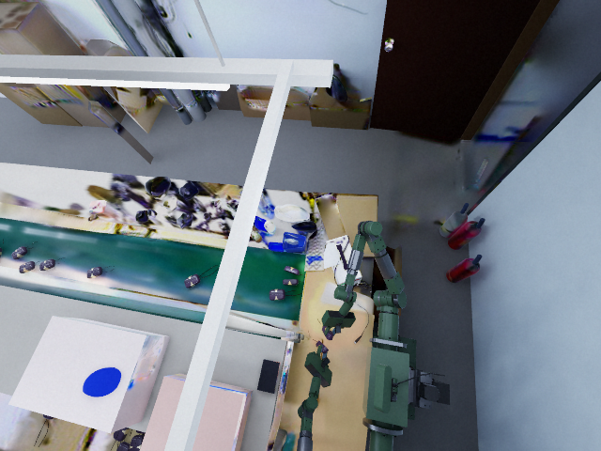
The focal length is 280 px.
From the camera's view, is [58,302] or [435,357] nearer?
[58,302]

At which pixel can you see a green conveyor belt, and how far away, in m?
(159,263), 1.976 m

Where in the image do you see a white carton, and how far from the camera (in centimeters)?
[137, 350], 109.4 centimeters

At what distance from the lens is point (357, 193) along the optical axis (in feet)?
9.371

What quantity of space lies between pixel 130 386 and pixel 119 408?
7.0 centimetres

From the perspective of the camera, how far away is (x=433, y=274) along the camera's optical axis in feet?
7.975

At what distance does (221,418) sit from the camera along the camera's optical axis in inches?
39.63

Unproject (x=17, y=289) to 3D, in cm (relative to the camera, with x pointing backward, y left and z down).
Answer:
(-146.9, 145.5, 33.1)

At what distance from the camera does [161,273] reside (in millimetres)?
1943

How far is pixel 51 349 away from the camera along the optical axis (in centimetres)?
114.3

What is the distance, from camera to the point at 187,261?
195.2cm

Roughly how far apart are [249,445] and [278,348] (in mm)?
354

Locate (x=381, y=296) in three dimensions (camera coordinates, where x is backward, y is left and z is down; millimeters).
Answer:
(-1372, -412, 353)

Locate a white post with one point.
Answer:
(248, 326)

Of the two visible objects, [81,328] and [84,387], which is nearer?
[84,387]

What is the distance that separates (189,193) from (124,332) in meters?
1.184

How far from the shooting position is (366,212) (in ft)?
6.056

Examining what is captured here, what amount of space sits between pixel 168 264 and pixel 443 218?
2.420 m

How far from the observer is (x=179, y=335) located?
1.261 metres

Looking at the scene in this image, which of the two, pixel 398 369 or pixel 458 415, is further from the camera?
pixel 458 415
